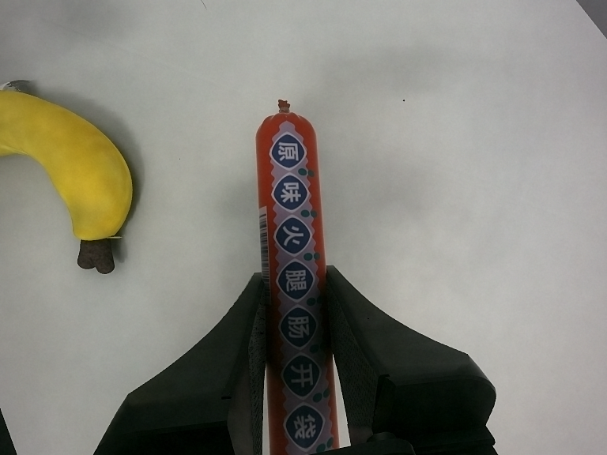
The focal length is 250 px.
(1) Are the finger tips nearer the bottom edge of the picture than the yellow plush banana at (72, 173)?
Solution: yes
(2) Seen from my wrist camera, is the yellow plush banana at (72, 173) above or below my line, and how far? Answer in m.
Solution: up: 0.038 meters
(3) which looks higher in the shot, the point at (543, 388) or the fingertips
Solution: the fingertips
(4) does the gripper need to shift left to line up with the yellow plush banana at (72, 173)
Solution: yes
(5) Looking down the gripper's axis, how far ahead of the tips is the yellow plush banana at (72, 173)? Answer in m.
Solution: around 0.085 meters
